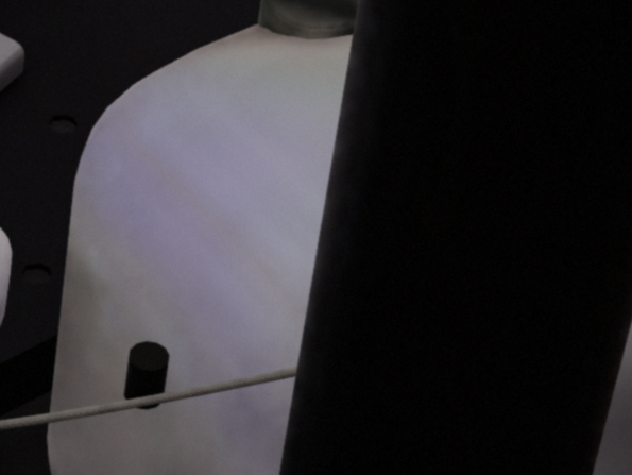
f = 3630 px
### Do you think the spot at column 96, row 154 or the spot at column 428, row 63 is closer to the camera?
The spot at column 428, row 63

### depth of the spot at column 342, row 170
Report lengths in cm.
Roughly 37.7 cm

### farther from camera: the spot at column 373, row 328 or the spot at column 205, row 332?
The spot at column 205, row 332

### From where this photo was taken, how far away is the spot at column 303, row 10, in cm?
Roughly 50.0 cm

